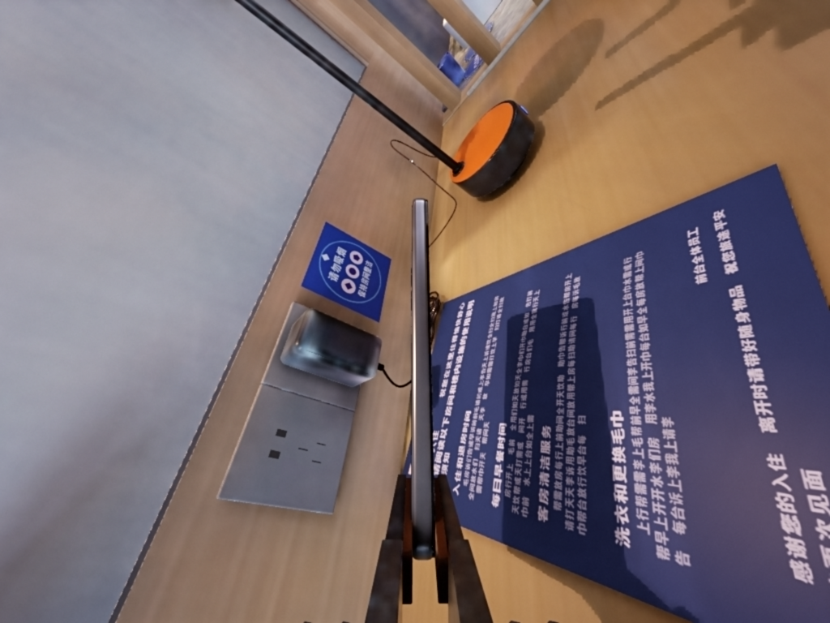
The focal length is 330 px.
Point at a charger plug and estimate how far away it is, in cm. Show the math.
Location: (357, 351)
Edge pixels: (289, 332), (384, 368)
Size in the image = √((384 − 289)² + (368 − 332)²) = 102 px
Actual size ≈ 9.2 cm
Distance from the camera = focal length × actual size / size in the image = 330 × 9.2 / 102 = 29.8 cm
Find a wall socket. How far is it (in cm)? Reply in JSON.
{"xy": [254, 477], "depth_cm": 24.2}
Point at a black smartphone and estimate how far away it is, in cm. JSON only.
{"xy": [425, 513], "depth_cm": 11.5}
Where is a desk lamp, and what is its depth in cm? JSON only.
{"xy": [506, 138], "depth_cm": 33.8}
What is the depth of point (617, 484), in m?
0.17
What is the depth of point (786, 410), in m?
0.13
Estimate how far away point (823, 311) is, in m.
0.14
